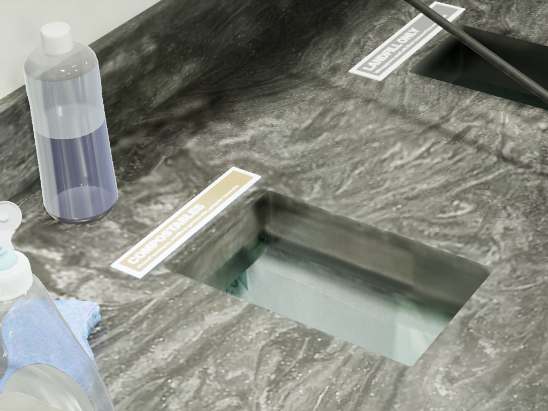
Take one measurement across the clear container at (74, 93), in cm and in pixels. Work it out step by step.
Actual size ≈ 6.4 cm
Edges: (34, 138), (106, 127)
Size in the image = √((106 − 34)² + (138 − 127)²) = 73 px
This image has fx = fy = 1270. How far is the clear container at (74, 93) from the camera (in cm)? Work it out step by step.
Depth = focal length × actual size / size in the image = 1270 × 6.4 / 73 = 111.3 cm
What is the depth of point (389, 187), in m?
1.182
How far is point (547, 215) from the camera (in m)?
1.135
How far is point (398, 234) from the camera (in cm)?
112.0
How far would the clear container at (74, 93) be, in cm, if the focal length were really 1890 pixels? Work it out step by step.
Depth = focal length × actual size / size in the image = 1890 × 6.4 / 73 = 165.7 cm
